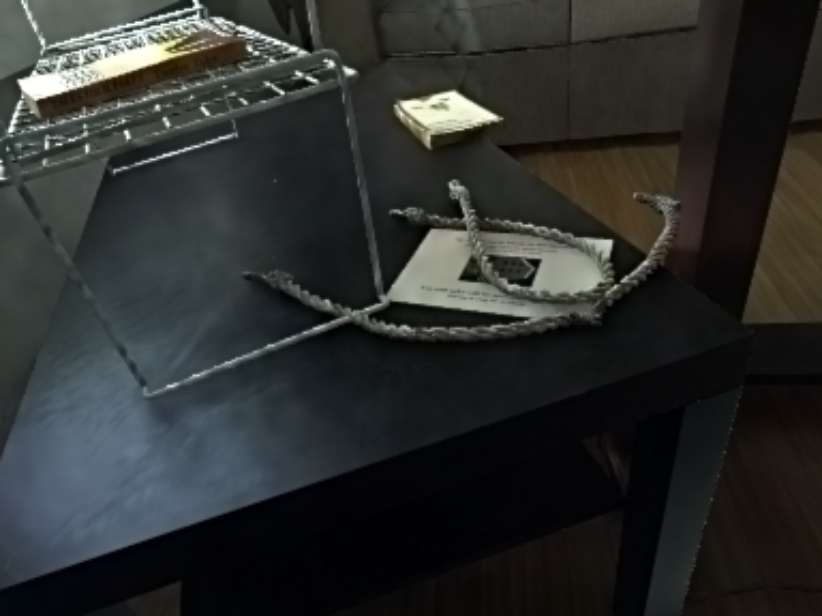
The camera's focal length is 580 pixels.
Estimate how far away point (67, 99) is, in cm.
45.8
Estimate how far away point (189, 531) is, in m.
0.36
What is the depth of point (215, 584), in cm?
57.2
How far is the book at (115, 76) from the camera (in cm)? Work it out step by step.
Real span ≈ 18.7 cm
Edge pixels: (26, 101), (246, 40)
Span in the image = √((246 - 26)² + (101 - 40)²) = 228 px
Depth = focal length × real span / span in the image = 580 × 18.7 / 228 = 47.6 cm
